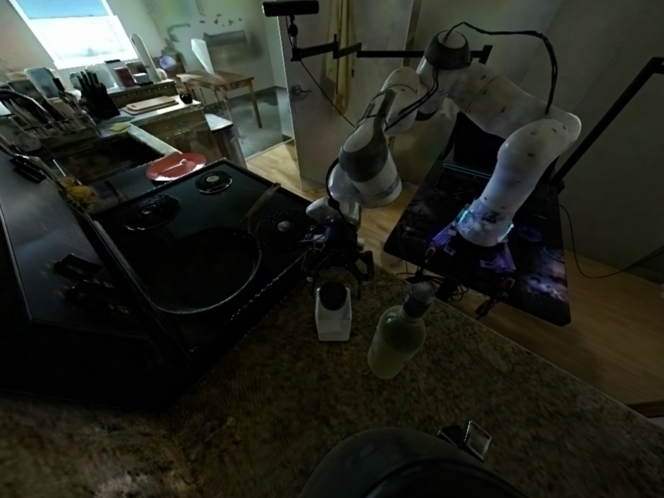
* **the white container located at (329, 324) ↔ the bottle located at (391, 336) distance:** 157 millimeters.
* **the white container located at (329, 324)-to-black pan located at (229, 264) depth gap:** 143 millimeters.
* **camera-to-bottle located at (391, 336) distance:** 335 millimeters.
* **depth at the point at (94, 175):** 1409 millimeters.
* **the point at (243, 312) depth:** 524 millimeters.
